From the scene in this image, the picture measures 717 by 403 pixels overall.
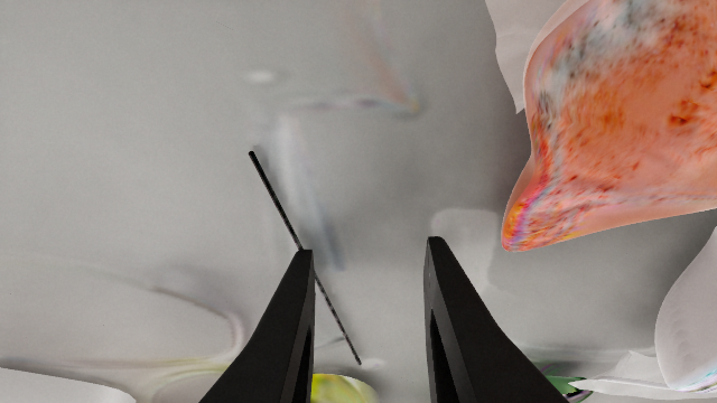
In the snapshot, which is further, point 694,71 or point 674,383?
point 674,383

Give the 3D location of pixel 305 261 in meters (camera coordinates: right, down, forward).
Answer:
(-0.011, 0.012, 0.127)

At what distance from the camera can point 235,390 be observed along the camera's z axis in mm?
93

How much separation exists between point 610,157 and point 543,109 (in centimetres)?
1.8

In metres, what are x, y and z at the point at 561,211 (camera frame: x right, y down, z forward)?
(0.038, 0.002, 0.117)

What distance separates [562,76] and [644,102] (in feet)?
0.050

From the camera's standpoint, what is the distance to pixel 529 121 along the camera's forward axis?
0.098 m

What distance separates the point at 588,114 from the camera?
96 mm

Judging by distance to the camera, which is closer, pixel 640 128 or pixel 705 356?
pixel 640 128

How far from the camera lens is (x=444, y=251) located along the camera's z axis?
125 mm

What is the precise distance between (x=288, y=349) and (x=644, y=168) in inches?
2.69

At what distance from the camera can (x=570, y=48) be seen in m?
0.089

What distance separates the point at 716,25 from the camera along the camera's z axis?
0.087 metres

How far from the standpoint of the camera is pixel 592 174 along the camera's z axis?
0.108 m

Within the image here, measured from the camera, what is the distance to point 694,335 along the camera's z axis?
0.140 metres

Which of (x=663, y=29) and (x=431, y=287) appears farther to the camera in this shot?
(x=431, y=287)

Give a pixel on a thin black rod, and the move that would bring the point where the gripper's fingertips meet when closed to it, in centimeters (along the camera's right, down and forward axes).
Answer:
(277, 204), offset (-1.8, -1.3, -1.3)

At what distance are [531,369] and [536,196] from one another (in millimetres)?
34
